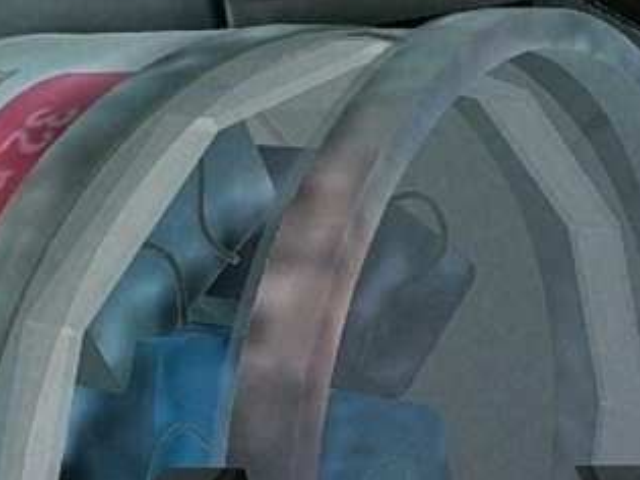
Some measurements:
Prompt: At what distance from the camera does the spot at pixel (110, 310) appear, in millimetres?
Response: The spot at pixel (110, 310) sits about 191 millimetres away.

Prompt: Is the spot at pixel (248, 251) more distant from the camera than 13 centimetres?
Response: yes

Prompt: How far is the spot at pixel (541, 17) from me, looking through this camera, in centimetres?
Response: Around 20 centimetres.

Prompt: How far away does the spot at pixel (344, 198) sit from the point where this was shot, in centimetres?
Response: About 17 centimetres.

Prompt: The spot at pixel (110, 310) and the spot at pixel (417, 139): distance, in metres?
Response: They're about 0.04 metres apart.

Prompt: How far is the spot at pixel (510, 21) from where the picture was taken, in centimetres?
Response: Depth: 19 centimetres.

